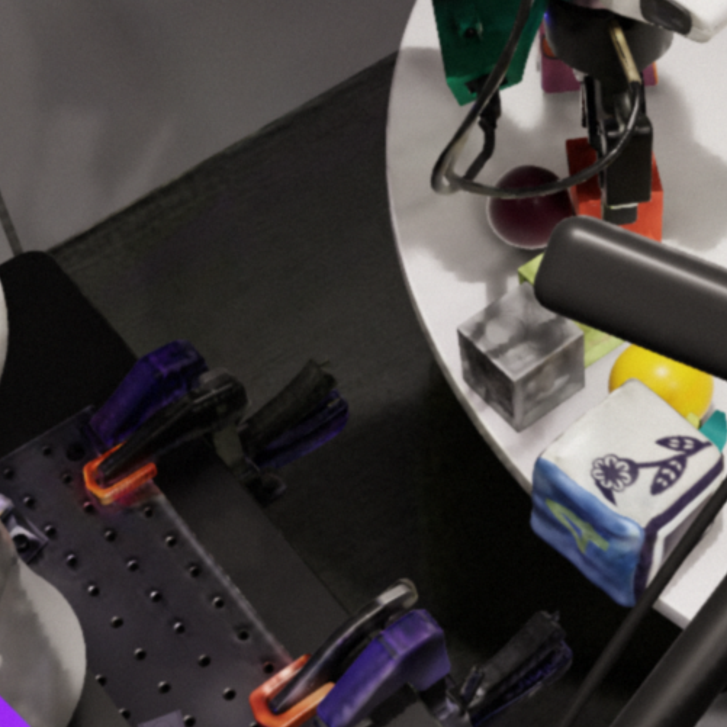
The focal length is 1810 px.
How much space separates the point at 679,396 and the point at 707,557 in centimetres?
9.4

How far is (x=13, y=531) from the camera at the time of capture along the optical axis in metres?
1.044

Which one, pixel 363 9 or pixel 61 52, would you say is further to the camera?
pixel 363 9

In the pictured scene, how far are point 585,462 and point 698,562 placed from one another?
0.345ft

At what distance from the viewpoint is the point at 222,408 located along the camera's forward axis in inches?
41.66

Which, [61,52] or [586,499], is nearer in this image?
[586,499]

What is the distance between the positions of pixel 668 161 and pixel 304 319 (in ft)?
3.081

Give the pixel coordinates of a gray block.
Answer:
[510, 360]

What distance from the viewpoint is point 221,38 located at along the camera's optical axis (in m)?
2.143

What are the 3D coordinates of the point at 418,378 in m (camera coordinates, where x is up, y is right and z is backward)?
(-0.016, 0.062, -2.038)

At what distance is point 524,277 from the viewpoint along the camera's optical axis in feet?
3.602

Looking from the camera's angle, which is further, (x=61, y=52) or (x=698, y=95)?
(x=61, y=52)

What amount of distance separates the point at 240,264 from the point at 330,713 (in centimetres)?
127.0

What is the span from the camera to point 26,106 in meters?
2.034

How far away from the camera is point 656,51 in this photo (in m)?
1.025

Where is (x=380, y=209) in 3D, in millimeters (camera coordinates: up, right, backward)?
(186, 21, -2193)

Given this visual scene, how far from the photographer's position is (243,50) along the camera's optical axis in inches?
85.70

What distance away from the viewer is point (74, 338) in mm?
1148
